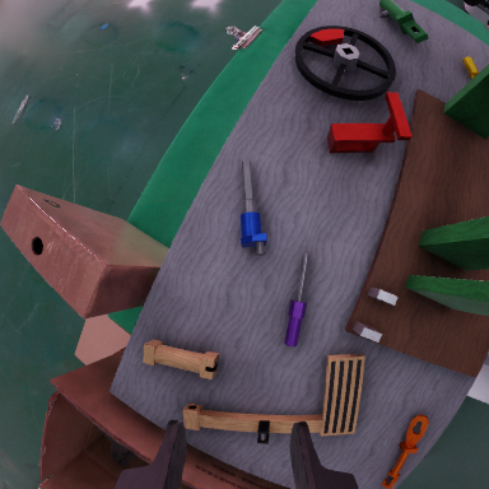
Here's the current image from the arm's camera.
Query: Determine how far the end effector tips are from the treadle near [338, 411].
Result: 16.0 cm
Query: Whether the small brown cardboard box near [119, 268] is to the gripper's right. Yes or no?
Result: no
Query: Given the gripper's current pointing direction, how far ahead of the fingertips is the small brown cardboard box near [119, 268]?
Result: 12.1 cm
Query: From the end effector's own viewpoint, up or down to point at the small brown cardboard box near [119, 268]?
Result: up
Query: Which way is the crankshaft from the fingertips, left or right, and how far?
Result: 0.8 cm right
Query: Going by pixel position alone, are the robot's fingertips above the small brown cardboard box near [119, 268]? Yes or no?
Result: no
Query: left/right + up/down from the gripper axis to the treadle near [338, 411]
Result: 8.9 cm right, 9.9 cm down
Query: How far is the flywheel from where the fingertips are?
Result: 33.9 cm
